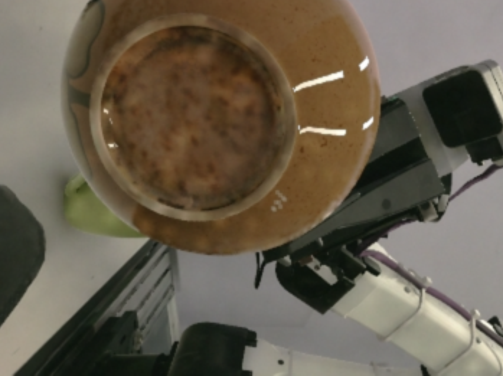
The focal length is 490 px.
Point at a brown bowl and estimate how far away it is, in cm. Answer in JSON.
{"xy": [199, 81], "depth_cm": 15.4}
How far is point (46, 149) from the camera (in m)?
0.465
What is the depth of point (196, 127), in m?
0.157
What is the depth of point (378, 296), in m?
0.402
